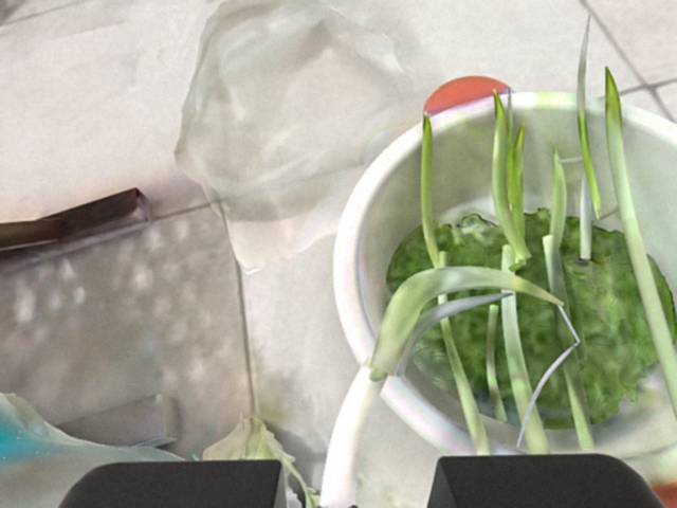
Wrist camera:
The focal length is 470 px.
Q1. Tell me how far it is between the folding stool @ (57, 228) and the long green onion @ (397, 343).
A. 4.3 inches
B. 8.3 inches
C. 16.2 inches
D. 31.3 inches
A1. C

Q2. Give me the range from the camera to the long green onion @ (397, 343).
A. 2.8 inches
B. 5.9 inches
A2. B

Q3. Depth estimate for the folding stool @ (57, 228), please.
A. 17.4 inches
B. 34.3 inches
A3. A

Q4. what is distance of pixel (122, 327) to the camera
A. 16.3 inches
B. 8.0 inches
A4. A

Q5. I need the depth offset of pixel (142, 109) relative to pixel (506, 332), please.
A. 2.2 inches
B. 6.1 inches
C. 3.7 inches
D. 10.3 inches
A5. D

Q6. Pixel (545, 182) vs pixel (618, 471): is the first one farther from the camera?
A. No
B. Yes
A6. B

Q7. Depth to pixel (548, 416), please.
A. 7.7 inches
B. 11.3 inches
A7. B

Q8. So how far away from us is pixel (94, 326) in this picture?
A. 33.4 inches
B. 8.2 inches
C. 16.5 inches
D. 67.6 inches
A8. C

